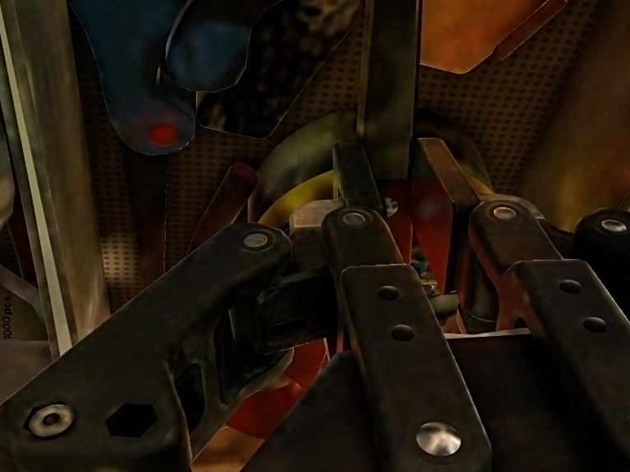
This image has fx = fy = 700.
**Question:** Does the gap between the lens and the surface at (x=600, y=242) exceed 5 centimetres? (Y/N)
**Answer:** Y

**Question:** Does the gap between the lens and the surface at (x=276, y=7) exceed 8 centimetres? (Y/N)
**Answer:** Y

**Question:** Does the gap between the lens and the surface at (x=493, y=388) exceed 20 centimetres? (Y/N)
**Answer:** N

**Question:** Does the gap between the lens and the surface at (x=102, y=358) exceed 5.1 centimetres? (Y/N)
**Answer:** Y

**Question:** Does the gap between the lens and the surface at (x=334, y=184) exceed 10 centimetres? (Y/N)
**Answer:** Y

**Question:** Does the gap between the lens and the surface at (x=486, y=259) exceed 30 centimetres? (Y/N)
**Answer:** N

